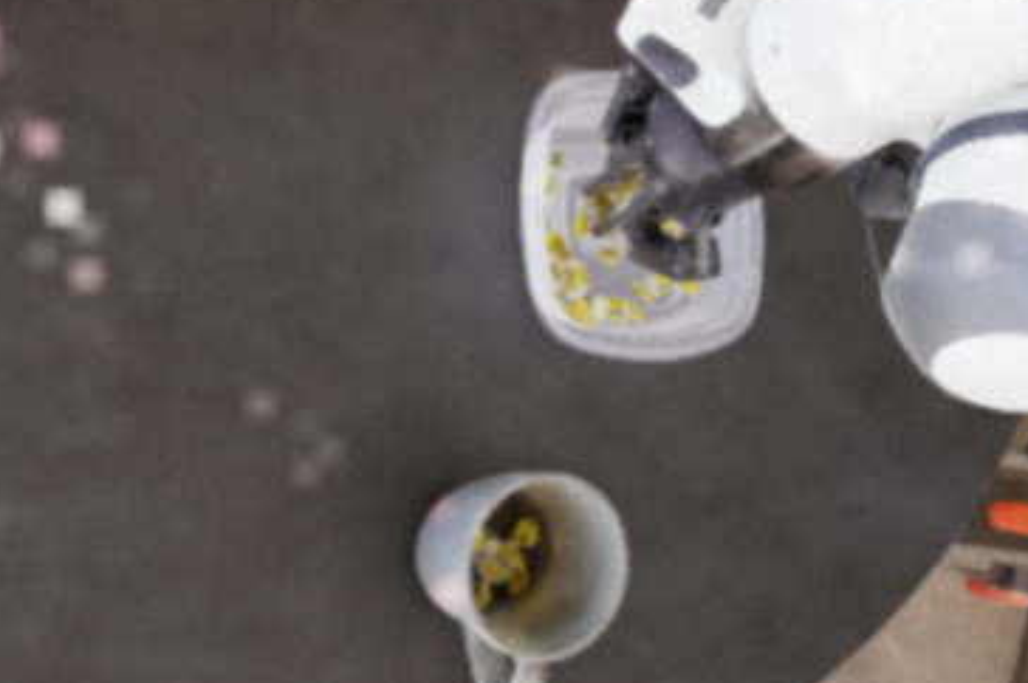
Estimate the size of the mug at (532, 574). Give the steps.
Actual size: about 9.8 cm
Opposite edges: (483, 477), (573, 654)
Apparent size = sqrt((573 - 483)^2 + (654 - 477)^2) = 199 px
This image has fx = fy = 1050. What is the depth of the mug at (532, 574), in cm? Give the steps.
Depth = focal length * actual size / apparent size = 1050 * 9.8 / 199 = 51.7 cm
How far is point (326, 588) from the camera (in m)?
0.568
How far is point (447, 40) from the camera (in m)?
0.653
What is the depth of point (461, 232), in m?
0.638
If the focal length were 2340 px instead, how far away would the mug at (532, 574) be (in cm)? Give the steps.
Depth = focal length * actual size / apparent size = 2340 * 9.8 / 199 = 115.2 cm
